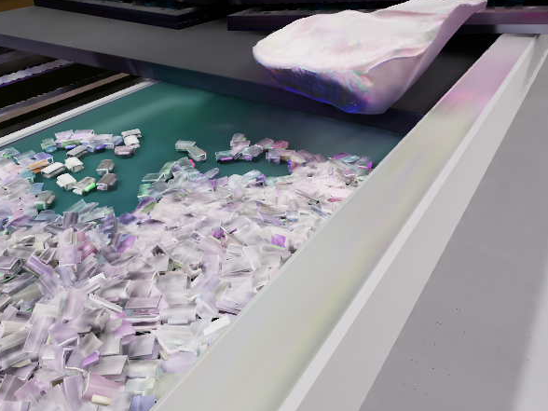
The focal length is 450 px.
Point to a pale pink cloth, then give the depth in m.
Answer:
(380, 69), 0.181 m

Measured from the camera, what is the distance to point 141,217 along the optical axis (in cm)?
17.5

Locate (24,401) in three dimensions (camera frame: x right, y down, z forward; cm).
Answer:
(-5.8, 4.6, 10.4)

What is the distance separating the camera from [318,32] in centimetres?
23.4

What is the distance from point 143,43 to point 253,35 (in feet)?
0.30

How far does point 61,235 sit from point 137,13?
1.118 ft

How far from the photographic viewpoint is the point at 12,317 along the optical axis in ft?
0.41

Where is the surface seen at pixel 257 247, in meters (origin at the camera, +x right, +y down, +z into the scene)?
(-0.005, 0.013, 0.147)

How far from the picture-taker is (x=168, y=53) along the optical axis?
338mm

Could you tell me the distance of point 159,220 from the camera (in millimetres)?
174

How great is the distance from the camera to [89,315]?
0.12 m

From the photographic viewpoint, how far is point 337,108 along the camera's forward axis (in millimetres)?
257

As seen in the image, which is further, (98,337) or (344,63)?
(344,63)

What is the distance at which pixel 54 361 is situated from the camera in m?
0.11

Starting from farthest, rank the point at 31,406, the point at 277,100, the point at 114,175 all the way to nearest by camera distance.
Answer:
1. the point at 277,100
2. the point at 114,175
3. the point at 31,406

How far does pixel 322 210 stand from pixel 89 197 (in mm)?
103

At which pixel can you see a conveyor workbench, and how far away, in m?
(5, 62), 0.496 m

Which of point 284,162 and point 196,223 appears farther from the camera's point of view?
point 284,162

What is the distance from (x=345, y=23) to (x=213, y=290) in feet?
0.54
